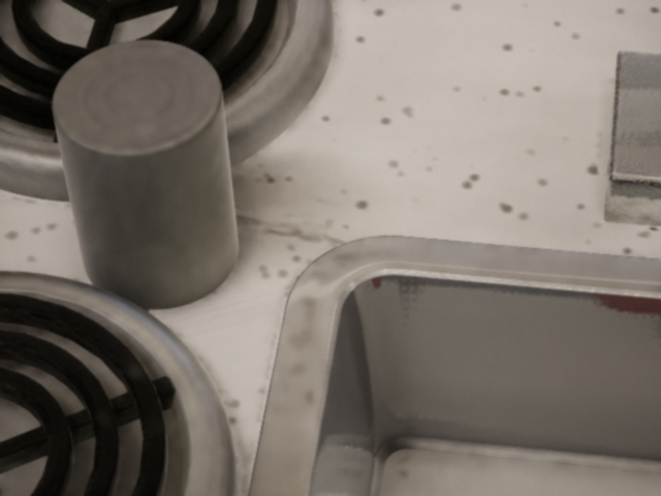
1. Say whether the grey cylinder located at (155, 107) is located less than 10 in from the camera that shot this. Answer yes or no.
No
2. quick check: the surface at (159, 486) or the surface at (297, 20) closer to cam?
The surface at (159, 486)
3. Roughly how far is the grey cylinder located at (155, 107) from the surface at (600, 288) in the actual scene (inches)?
5.1 in
